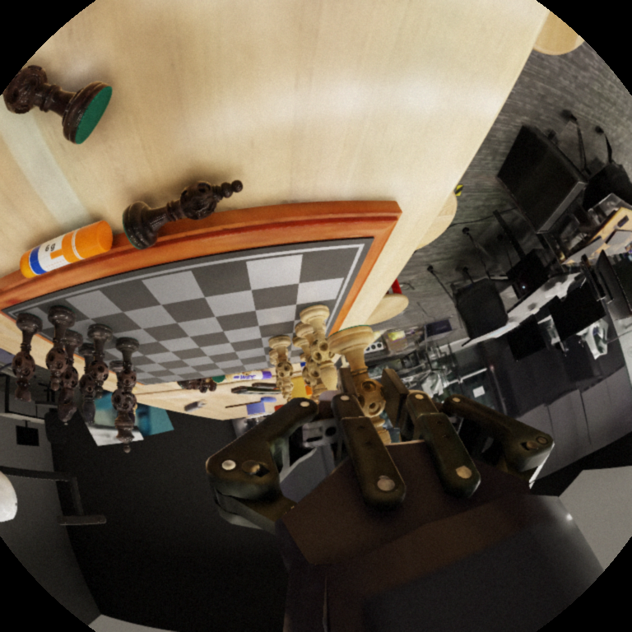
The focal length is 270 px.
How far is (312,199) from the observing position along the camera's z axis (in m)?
0.163

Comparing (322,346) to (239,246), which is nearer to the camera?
(239,246)

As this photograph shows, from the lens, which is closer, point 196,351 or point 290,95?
point 290,95

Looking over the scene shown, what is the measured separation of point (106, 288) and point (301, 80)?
0.606ft

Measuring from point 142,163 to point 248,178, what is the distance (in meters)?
0.062

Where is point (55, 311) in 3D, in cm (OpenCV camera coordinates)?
(-21.4, -0.4, 14.3)

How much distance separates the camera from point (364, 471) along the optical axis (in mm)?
66

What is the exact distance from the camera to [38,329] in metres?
0.147

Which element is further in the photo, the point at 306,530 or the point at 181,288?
the point at 181,288

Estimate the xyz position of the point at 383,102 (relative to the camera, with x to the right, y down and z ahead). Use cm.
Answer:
(3.5, -11.0, 10.3)

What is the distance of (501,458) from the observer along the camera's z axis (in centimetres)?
7.9

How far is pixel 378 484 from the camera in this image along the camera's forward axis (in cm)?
6.0

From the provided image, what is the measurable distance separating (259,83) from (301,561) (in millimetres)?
167

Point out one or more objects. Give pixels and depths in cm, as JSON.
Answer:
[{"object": "dark brown pawn", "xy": [93, 331], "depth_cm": 18.7}]

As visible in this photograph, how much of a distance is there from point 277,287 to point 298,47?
0.174 m

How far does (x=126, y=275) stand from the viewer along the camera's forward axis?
0.149m

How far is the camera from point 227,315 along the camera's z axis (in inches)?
9.56

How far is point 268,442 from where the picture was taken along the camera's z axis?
8.4 centimetres
